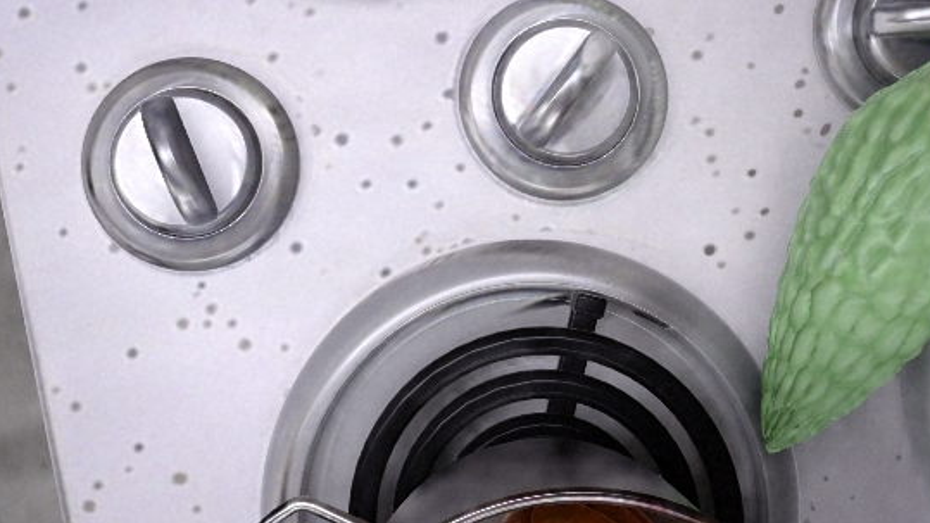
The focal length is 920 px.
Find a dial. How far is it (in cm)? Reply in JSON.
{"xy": [175, 187], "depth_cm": 20.5}
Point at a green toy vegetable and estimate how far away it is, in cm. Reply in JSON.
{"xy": [865, 290], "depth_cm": 19.5}
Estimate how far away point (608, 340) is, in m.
0.212
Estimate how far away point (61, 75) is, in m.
0.224
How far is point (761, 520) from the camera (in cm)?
22.1
